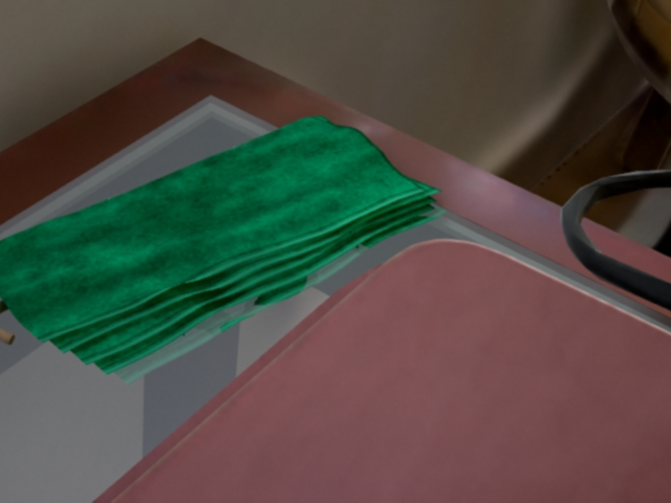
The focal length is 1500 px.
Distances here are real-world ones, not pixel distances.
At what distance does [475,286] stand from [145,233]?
0.164m

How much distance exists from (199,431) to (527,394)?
0.136 m

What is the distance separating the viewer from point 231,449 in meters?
0.575

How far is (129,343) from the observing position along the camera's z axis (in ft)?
2.195

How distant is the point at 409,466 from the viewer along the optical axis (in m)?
0.577

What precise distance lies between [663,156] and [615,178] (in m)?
1.171

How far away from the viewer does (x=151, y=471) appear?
56.6 centimetres

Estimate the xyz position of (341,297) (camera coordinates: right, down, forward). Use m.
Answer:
(0.003, 0.022, 0.706)

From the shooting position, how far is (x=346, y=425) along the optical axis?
59.1 cm

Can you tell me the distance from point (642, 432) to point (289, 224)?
0.217 meters

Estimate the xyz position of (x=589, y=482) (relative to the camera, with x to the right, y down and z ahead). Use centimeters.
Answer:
(9.8, 9.0, 57.9)

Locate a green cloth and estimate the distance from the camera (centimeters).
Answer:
(296, 203), 74.8 centimeters

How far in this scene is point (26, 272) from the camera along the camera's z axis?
0.688m

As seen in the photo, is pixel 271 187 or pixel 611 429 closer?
pixel 611 429

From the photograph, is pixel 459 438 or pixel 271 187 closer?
pixel 459 438

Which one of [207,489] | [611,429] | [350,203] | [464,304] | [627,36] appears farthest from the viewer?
[627,36]

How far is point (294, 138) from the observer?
0.792 meters

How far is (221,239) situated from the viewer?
721 millimetres
